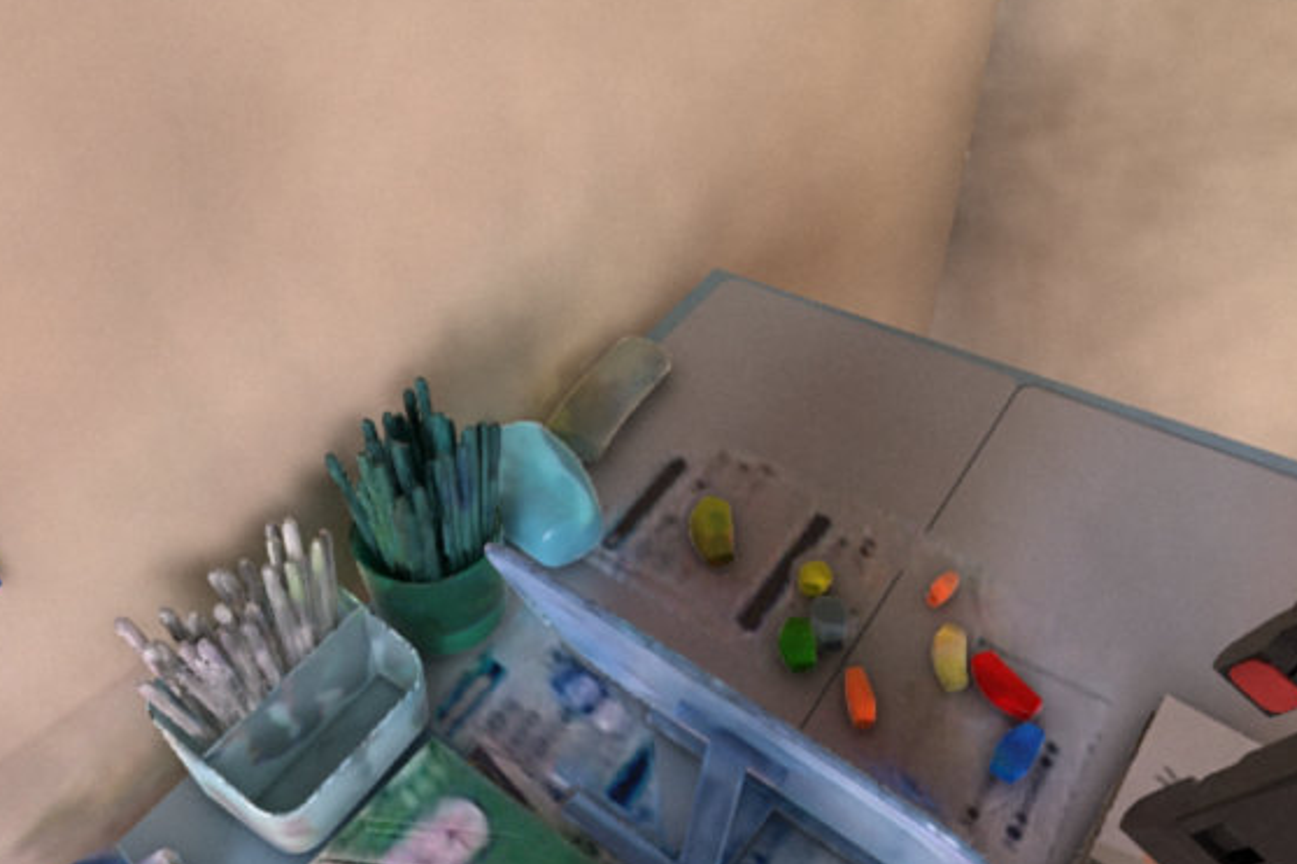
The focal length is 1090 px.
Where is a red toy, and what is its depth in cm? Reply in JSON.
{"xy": [1002, 678], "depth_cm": 75.7}
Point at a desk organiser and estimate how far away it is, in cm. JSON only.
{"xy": [264, 774], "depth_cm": 70.8}
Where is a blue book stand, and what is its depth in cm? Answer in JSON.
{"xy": [820, 781], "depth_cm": 54.8}
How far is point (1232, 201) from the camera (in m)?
1.668
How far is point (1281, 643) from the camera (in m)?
0.580
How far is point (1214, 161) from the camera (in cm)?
164.7
